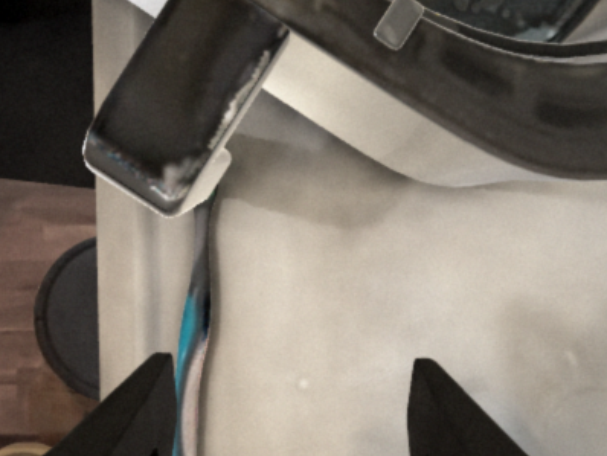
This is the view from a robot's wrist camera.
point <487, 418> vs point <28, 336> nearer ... point <487, 418>
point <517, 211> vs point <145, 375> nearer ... point <145, 375>
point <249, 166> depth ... 31.3cm
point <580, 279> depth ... 32.0cm
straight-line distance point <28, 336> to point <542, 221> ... 114.8cm
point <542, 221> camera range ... 31.7cm
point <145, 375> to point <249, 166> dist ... 22.1cm
